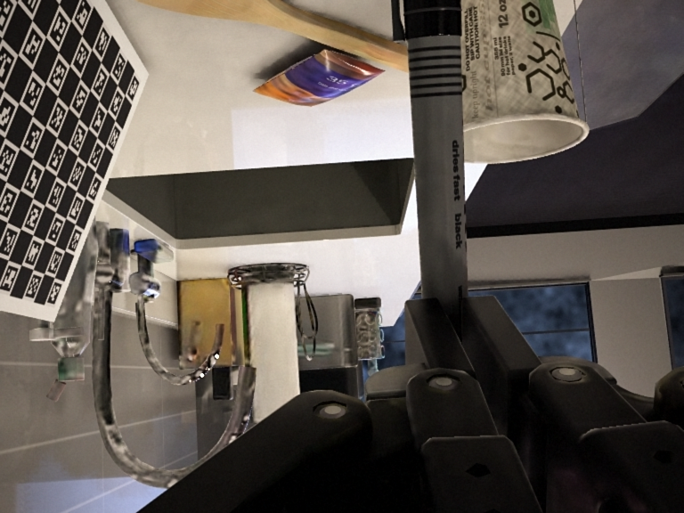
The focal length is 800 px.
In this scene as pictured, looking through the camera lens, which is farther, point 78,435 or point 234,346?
point 234,346

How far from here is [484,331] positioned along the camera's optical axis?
0.493ft

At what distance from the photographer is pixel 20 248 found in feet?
1.614

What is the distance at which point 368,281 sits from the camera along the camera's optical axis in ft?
7.028

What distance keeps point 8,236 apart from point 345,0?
260mm

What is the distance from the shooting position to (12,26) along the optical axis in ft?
1.316

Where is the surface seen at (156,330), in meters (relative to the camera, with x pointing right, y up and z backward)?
(-0.402, -0.161, -1.729)

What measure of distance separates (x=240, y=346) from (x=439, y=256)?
6.287 feet

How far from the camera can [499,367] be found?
0.461ft

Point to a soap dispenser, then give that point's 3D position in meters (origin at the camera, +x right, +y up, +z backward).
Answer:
(43, 335), at (-0.300, -0.079, -0.802)

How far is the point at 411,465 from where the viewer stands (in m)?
0.121

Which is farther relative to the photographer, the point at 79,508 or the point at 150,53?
the point at 79,508

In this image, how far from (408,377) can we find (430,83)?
60 millimetres

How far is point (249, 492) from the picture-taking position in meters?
0.101

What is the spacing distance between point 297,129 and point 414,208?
45.4cm

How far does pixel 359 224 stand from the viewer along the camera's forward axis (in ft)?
4.773

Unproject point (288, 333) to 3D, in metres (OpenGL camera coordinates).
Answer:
(-0.115, -0.164, -1.701)

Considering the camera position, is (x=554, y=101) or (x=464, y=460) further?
(x=554, y=101)
